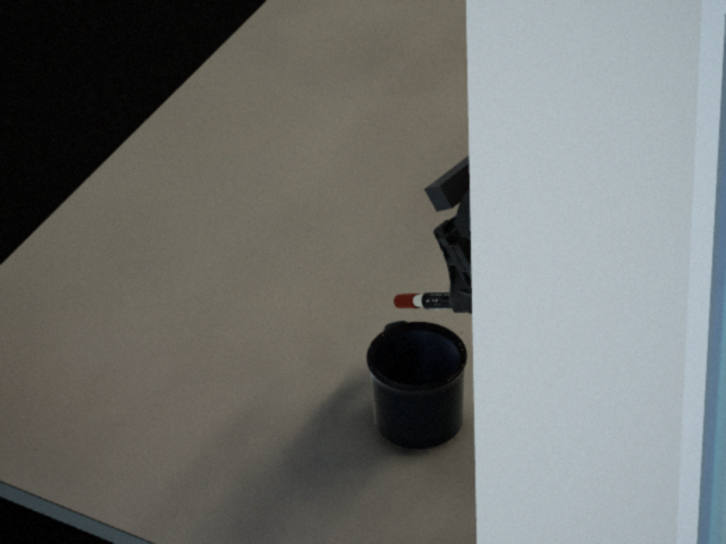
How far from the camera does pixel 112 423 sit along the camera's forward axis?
302.3 centimetres

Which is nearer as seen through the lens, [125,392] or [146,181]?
[125,392]

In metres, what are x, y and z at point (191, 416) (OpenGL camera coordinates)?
(-0.183, -0.154, -3.027)

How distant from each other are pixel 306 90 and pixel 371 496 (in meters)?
0.695

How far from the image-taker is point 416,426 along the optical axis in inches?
116.08

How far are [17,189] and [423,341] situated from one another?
1.792 metres

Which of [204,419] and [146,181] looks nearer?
[204,419]

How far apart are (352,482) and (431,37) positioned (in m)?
0.772

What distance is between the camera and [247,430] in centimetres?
300.7

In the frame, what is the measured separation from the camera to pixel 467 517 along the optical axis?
289.9cm

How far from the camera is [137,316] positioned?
10.334 ft

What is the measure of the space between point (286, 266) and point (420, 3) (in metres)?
0.520

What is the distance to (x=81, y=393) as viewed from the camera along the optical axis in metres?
3.060

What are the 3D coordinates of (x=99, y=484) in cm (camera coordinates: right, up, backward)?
(-27.4, -22.1, -295.5)

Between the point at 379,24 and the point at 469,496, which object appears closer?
the point at 469,496

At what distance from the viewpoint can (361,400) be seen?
3.034 metres

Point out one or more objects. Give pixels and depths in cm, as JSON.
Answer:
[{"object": "marker", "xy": [424, 302], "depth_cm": 287.5}, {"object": "dark blue mug", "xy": [419, 376], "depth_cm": 302.5}]

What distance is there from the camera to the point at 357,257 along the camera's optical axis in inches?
126.38
